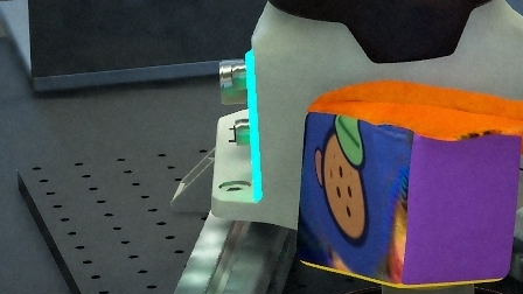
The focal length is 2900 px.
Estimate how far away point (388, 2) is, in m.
1.383
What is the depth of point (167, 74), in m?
1.947
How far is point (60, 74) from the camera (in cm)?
192.7
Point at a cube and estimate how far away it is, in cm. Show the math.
Position in the image: (434, 218)
Edge pixels: (300, 192), (515, 218)
Size in the image = sqrt((515 - 300)^2 + (218 - 192)^2) = 217 px
Real size: about 10.0 cm
Distance from the camera = focal length * real size / size in the image = 2900 * 10.0 / 217 = 133.6 cm
